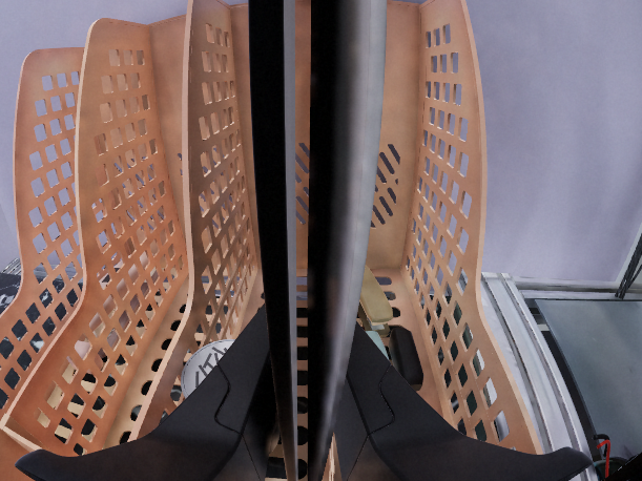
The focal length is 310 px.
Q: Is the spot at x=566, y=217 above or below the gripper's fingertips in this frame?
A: above
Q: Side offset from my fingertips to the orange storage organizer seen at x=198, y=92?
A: 6.0 cm to the left
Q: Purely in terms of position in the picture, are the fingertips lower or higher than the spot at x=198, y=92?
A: lower
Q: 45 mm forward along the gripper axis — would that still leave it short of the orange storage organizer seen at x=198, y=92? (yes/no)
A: yes
